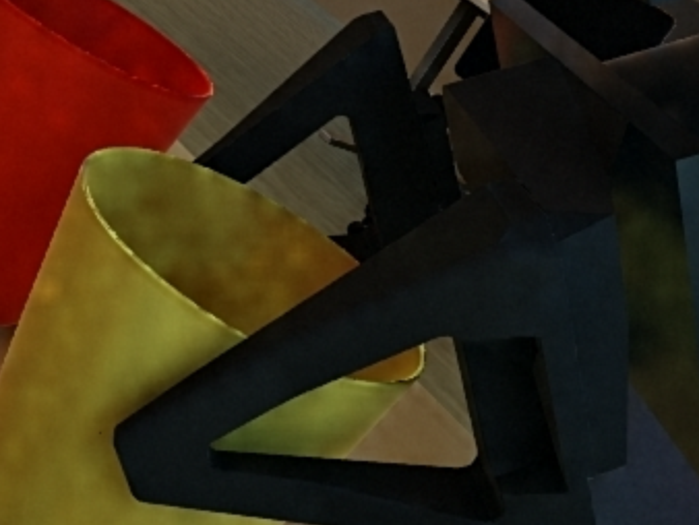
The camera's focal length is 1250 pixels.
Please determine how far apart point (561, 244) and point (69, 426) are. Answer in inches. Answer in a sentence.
A string stretched from point (561, 244) to point (69, 426) would measure 3.7 inches.
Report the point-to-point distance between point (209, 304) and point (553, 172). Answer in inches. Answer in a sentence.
distance from point (209, 304) to point (553, 172) is roughly 4.1 inches
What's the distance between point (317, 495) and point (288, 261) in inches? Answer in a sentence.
The vector from point (317, 495) to point (288, 261) has a length of 3.1 inches.
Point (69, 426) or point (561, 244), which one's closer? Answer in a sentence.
Weighing point (561, 244) against point (69, 426) for camera distance, the nearer is point (561, 244).
